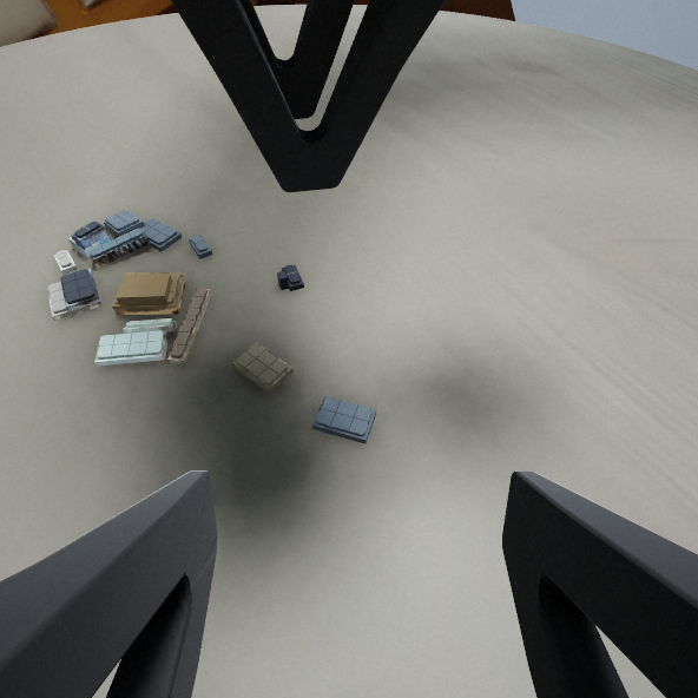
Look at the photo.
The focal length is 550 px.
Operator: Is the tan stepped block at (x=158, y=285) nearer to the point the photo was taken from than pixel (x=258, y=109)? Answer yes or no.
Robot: No
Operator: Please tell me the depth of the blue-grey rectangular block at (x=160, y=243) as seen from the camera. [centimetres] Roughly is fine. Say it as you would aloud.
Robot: Thirty-one centimetres
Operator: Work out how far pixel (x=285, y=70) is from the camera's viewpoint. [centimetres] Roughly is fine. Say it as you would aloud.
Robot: Fifteen centimetres
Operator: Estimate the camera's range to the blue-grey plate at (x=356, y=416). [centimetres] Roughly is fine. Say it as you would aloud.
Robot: Twenty-three centimetres
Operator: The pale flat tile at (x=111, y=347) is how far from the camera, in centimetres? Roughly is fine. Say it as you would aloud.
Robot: Twenty-six centimetres
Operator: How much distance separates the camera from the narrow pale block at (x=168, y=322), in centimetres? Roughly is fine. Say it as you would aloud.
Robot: Twenty-six centimetres
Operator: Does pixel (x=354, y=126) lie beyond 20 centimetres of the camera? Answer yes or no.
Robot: No
